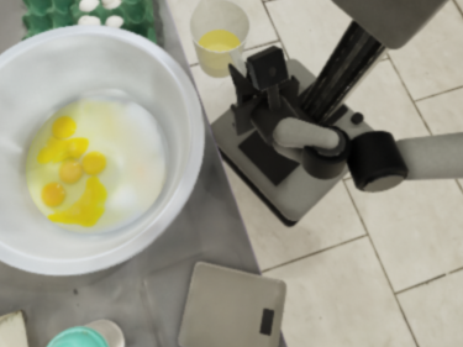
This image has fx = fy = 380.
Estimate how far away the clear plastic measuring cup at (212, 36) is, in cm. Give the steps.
Physical size ≈ 9.3 cm
Opposite edges: (191, 36), (247, 36)
Size in the image = 247 - 191 = 56 px
Distance = focal length × physical size / size in the image = 380 × 9.3 / 56 = 63.1 cm
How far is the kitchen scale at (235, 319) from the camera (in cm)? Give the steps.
Physical size ≈ 16.3 cm
Opposite edges: (186, 303), (281, 326)
Size in the image = √((281 - 186)² + (326 - 303)²) = 98 px
Distance = focal length × physical size / size in the image = 380 × 16.3 / 98 = 63.2 cm
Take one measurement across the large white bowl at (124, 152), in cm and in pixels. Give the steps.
Physical size ≈ 40.1 cm
Opposite edges: (74, 26), (74, 275)
Size in the image = 275 - 26 = 249 px
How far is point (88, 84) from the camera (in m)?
0.75
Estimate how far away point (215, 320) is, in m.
0.64
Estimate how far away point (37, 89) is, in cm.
70.2
